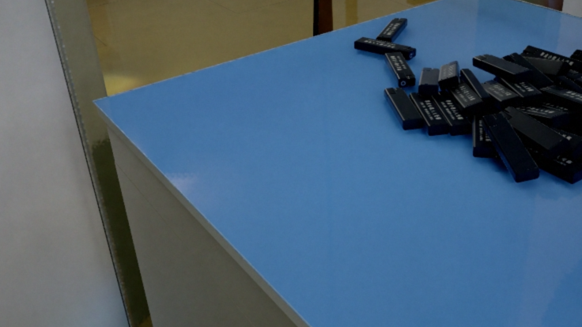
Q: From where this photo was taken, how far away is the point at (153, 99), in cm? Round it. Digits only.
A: 75
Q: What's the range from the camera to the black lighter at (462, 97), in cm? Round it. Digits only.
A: 65
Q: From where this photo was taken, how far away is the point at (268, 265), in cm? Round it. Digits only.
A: 48
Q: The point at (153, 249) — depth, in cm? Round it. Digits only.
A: 77
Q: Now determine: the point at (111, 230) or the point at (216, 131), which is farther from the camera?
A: point at (111, 230)
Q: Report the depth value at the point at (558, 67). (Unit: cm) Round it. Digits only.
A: 67
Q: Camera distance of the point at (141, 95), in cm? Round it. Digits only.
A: 76
